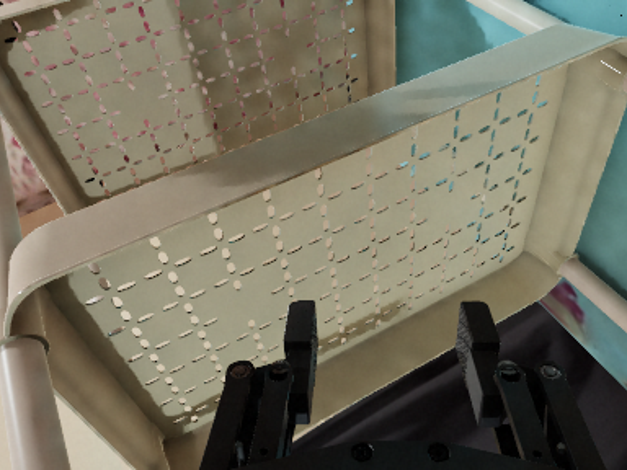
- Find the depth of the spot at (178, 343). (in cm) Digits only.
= 36
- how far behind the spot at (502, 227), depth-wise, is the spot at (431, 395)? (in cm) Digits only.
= 38
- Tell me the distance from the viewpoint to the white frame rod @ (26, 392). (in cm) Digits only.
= 23
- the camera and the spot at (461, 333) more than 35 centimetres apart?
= No
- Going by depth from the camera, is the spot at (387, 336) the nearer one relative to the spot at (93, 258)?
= No
